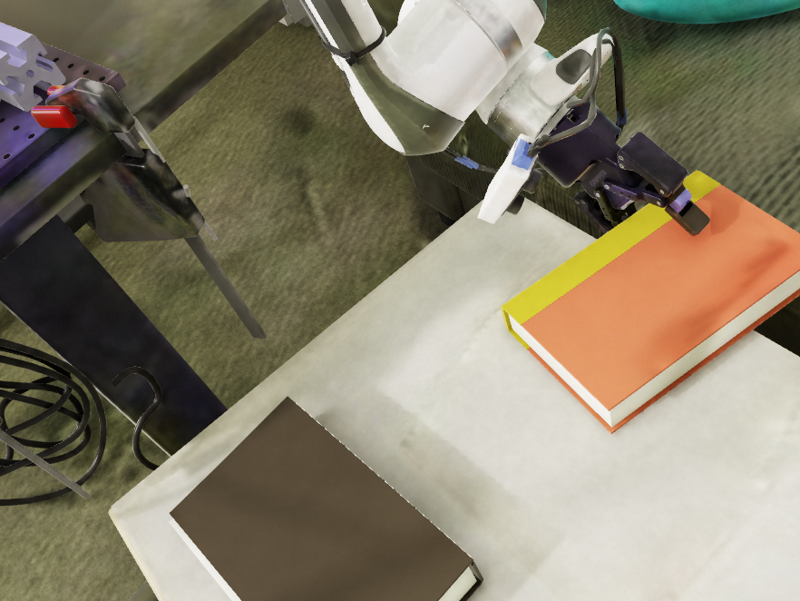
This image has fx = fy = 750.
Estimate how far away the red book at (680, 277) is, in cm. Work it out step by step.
Actual size ~ 24.7 cm
Endpoints: (551, 373), (768, 213)
Apparent size = sqrt((768 - 551)**2 + (373 - 213)**2) = 270 px
Depth = focal length * actual size / apparent size = 750 * 24.7 / 270 = 68.6 cm
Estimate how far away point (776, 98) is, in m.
0.846
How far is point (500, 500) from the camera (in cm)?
64.6
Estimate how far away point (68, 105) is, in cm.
58.3
